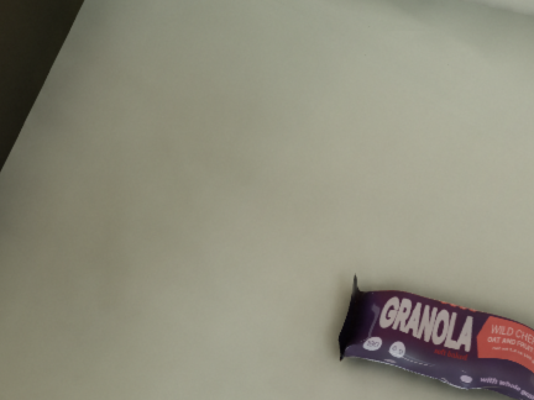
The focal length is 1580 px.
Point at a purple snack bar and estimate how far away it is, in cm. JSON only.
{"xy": [492, 343], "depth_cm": 86.0}
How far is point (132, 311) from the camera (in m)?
0.897
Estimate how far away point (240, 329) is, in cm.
88.9
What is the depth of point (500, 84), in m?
0.957
